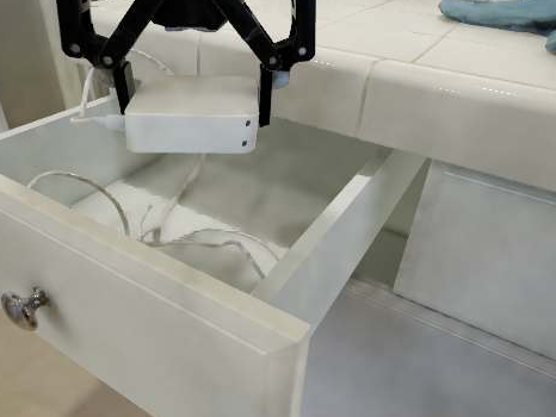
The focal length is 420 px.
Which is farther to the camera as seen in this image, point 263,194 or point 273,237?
point 263,194

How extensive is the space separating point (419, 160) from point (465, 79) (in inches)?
10.35

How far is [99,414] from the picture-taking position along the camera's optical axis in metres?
1.01

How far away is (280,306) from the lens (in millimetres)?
244

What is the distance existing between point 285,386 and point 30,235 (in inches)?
6.82

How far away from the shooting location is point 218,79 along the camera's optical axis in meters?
0.30

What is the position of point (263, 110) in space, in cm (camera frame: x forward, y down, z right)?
(27.6, -6.5, -1.0)

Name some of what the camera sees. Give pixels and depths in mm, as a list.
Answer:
- blue cloth (516, 14): 428 mm
- white power adapter (228, 104): 261 mm

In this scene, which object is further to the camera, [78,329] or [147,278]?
[78,329]

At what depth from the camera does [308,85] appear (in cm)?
33.4

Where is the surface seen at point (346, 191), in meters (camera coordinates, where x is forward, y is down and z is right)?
(0.320, -0.013, 0.052)

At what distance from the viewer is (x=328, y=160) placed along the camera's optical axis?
567 millimetres

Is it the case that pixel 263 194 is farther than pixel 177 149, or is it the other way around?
pixel 263 194

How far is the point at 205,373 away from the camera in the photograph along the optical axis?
0.21 metres

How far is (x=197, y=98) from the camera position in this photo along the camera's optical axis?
0.872 feet

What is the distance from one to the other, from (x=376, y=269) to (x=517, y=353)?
0.49m

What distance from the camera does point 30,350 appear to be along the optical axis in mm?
1142

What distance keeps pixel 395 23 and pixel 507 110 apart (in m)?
0.23
